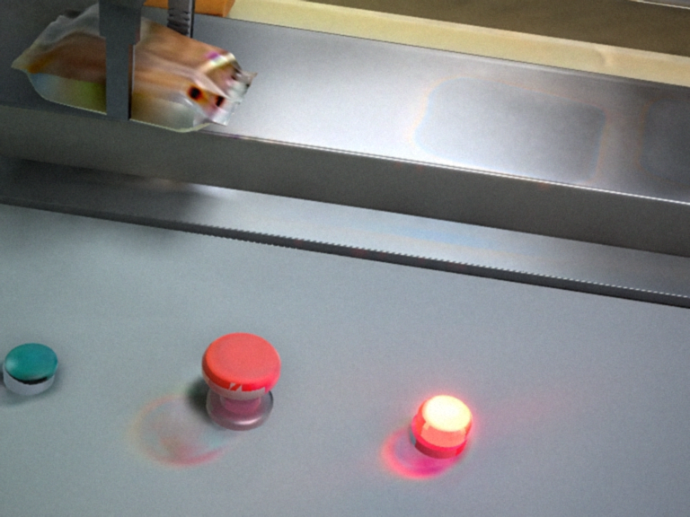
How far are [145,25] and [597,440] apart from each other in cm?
31.6

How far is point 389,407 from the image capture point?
70.7cm

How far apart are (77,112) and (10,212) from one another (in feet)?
0.220

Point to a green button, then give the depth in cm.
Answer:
(31,356), 69.1 cm

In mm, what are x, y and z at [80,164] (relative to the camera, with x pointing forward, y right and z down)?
(818, -152, -54)

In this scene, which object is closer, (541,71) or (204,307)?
(204,307)

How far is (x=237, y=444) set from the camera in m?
0.679

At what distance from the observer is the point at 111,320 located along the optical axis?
0.732 metres

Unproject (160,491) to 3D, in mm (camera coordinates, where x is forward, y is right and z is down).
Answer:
(653, -85, 107)

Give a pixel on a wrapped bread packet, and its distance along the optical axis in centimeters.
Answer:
(172, 72), 71.6 centimeters

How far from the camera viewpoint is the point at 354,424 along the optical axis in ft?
2.285

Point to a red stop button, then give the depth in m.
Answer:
(247, 360), 0.675 m

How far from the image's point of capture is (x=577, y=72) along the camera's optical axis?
34.53 inches

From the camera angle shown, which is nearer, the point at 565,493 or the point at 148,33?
the point at 565,493

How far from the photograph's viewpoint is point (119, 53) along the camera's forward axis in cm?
68.5

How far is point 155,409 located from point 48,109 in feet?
0.668

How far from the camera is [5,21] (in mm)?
855

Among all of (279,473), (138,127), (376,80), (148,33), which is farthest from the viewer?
(376,80)

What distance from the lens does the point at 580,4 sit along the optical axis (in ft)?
3.130

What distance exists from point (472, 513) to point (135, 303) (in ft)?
0.688
